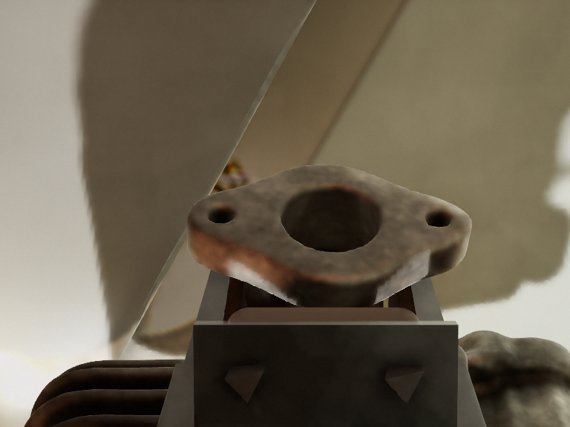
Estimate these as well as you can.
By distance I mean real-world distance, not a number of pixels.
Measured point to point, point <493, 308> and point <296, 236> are 17.1 cm apart.
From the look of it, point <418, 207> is 16.6 cm from the camera.
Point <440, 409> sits 8.9 cm from the camera.
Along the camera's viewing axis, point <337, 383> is 8.9 cm out.
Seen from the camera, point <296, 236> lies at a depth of 17.5 cm.
